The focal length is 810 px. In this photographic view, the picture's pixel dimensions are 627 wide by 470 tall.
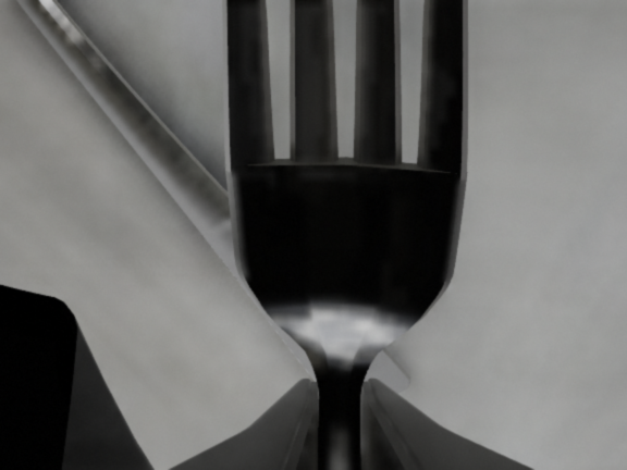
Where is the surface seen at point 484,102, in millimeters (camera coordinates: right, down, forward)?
(36, -28, 170)

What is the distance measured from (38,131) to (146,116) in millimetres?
31

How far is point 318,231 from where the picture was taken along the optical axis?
109 millimetres

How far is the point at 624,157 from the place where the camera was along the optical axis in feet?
0.572

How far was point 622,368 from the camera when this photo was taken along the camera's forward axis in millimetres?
193

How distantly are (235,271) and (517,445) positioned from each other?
0.300ft

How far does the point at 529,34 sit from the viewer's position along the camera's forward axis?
162mm

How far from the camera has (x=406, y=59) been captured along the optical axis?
0.545 ft

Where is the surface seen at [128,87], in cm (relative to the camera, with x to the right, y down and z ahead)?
(-3.7, -2.9, 16.1)

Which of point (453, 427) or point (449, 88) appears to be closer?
point (449, 88)

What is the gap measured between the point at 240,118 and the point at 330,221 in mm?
19

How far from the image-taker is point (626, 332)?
190 mm

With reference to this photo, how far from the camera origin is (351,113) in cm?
17.3

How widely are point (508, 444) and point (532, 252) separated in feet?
0.192

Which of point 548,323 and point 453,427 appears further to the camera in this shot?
point 453,427

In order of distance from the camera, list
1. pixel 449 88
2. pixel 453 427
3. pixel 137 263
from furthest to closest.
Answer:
pixel 453 427, pixel 137 263, pixel 449 88

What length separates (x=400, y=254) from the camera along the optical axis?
10.8 centimetres

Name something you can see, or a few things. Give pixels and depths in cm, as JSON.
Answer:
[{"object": "fork", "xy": [371, 232], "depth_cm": 10.8}]
